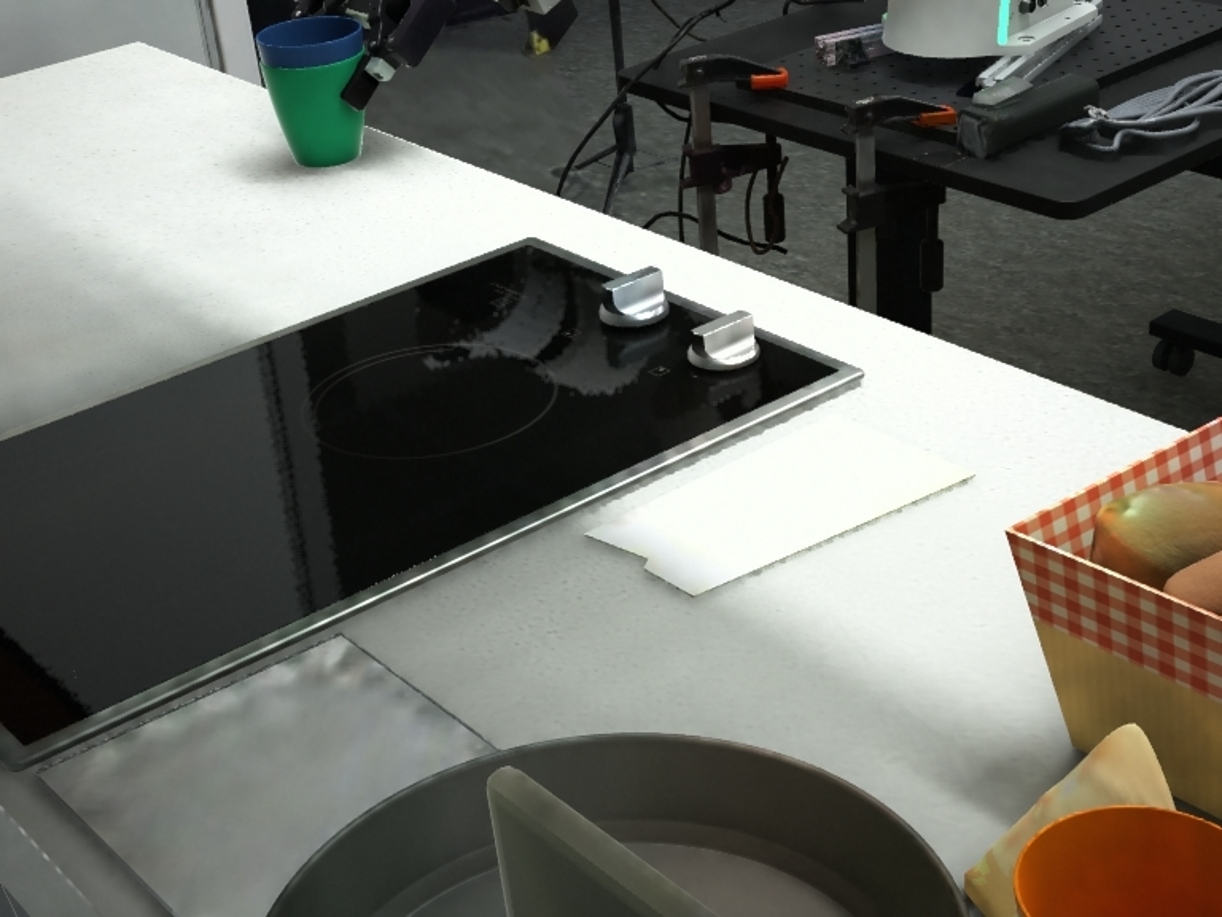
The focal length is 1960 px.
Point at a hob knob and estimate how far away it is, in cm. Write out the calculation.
Pixel: (727, 338)
Edge pixels: (689, 348), (754, 337)
Span in the image = sqrt((754 - 689)^2 + (348 - 337)^2) = 66 px
True span ≈ 3.8 cm
Depth = focal length * true span / span in the image = 1960 * 3.8 / 66 = 112.8 cm
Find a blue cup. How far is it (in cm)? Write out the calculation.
Pixel: (317, 39)
Edge pixels: (259, 49), (362, 35)
Span in the image = sqrt((362 - 259)^2 + (49 - 35)^2) = 104 px
True span ≈ 7.5 cm
Depth = focal length * true span / span in the image = 1960 * 7.5 / 104 = 141.3 cm
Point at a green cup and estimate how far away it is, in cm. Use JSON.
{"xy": [317, 93], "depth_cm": 142.1}
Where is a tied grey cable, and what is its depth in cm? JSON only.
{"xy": [1141, 109], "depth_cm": 181.1}
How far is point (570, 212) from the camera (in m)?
1.341
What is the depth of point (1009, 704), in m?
0.806
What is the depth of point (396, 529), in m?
0.962
